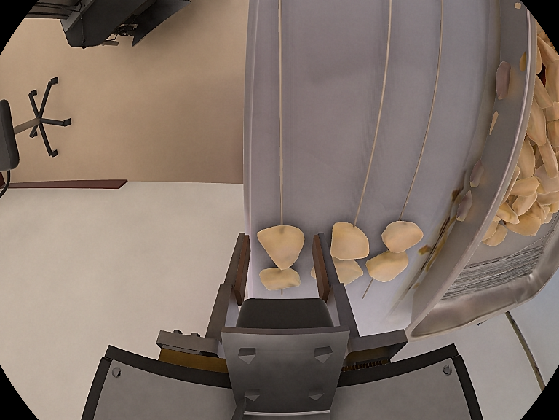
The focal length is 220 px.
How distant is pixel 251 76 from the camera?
0.376 ft

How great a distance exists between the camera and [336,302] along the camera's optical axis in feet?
0.30

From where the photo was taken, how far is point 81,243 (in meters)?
0.56

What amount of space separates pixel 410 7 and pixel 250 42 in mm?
105

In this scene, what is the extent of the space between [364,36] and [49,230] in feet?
3.88

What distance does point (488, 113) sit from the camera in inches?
4.05

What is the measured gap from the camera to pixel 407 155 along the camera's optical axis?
12.7 centimetres

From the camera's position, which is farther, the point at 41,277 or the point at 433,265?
the point at 41,277

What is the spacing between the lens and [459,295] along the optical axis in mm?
205

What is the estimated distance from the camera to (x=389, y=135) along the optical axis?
0.397ft

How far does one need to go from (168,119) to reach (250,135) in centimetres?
91.5

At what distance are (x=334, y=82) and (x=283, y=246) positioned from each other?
108 millimetres

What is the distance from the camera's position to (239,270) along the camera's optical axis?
116mm

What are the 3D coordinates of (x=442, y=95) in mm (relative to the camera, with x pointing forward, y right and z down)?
(103, 107, -75)

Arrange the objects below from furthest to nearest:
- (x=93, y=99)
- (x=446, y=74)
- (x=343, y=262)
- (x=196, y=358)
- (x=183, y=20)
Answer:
1. (x=93, y=99)
2. (x=183, y=20)
3. (x=343, y=262)
4. (x=446, y=74)
5. (x=196, y=358)

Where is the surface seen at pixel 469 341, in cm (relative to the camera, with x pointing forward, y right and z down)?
(35.2, 50.2, 34.8)

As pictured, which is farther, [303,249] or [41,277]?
[41,277]
